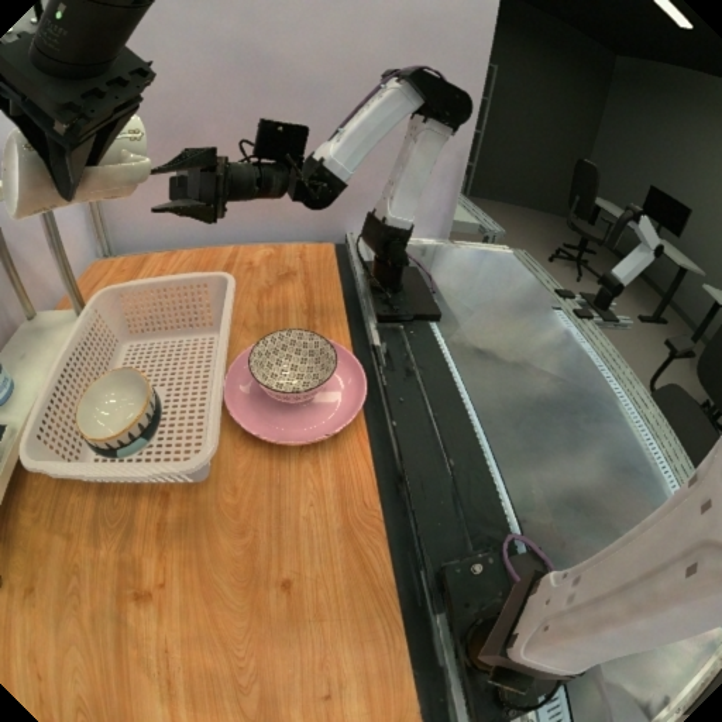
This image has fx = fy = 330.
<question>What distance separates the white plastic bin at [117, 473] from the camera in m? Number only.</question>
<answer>0.242</answer>
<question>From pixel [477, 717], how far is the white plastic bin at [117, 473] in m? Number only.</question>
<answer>0.417</answer>
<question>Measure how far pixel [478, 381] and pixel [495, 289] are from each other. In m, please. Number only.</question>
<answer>0.331</answer>
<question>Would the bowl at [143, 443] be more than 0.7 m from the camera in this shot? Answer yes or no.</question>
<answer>no</answer>
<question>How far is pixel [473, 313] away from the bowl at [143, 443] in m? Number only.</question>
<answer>0.619</answer>
